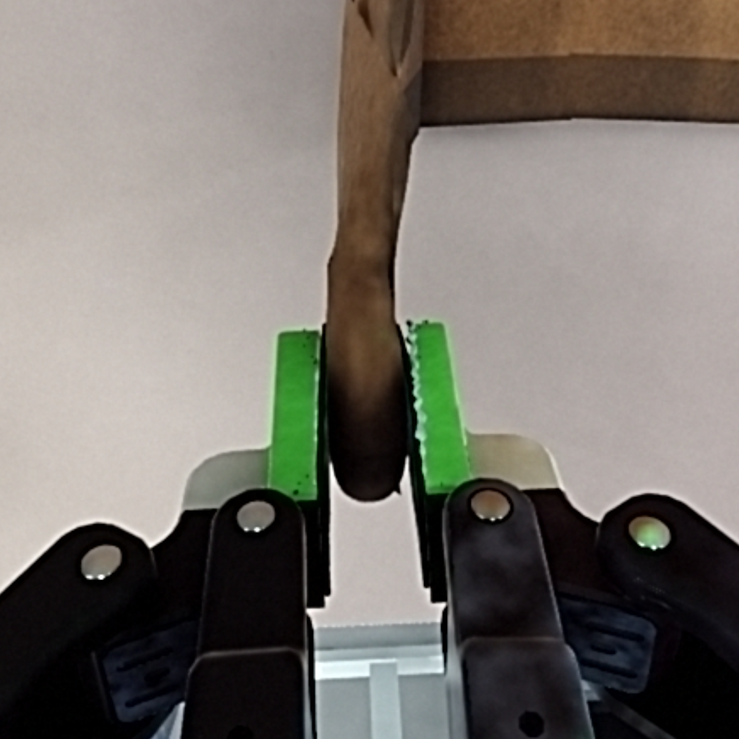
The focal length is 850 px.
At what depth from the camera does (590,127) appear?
1.090 feet

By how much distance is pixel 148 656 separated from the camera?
0.111m

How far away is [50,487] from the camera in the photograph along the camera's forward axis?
445mm

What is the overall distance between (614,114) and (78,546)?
280 millimetres

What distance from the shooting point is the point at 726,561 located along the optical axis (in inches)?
4.14

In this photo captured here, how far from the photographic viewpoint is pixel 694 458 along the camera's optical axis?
0.448 m

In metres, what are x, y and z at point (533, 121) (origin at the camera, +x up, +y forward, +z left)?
(0.099, 0.322, -0.065)

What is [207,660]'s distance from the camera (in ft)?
0.310

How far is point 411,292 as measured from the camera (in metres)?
0.379

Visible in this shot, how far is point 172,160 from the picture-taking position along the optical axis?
33.5cm

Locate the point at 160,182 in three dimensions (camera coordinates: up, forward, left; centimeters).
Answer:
(7.9, 34.1, 8.7)

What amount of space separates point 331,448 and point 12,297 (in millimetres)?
277

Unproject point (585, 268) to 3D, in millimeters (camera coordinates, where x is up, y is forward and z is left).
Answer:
(48, 375, -95)

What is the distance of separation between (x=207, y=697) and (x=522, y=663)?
0.102ft

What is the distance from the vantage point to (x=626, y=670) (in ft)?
0.377
